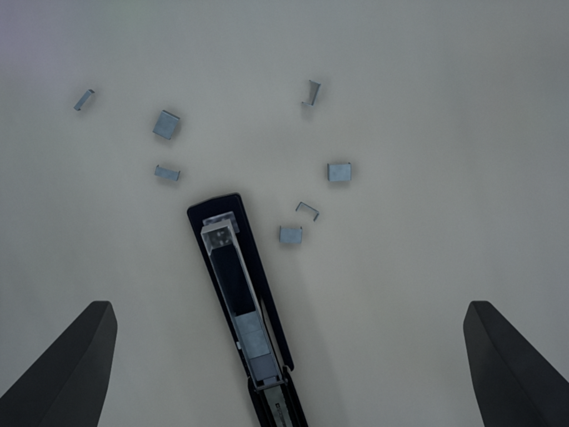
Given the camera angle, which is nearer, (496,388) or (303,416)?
(496,388)

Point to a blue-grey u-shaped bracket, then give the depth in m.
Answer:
(342, 170), 0.303 m

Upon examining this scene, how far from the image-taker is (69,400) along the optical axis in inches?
4.23

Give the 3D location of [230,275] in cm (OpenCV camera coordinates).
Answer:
(-3.0, 3.4, 29.7)

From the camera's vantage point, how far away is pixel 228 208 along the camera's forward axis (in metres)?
0.302

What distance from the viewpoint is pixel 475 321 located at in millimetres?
125

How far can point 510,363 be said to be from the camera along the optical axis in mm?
109

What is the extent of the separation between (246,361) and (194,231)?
79 mm

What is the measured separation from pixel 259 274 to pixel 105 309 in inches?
7.53

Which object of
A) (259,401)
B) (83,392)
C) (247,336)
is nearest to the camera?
(83,392)

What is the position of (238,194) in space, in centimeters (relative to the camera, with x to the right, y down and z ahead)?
(-2.6, -1.0, 30.1)

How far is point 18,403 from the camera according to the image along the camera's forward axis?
0.100 meters

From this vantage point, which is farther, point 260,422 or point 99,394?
point 260,422

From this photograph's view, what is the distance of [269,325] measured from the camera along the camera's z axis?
314mm

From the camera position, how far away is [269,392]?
0.312m

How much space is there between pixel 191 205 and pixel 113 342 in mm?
179

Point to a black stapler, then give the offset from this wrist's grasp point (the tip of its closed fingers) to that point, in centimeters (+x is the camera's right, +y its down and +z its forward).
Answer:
[251, 287], offset (-1.9, 1.6, 16.3)

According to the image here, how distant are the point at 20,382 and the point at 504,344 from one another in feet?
0.325

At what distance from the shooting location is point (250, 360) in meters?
0.305
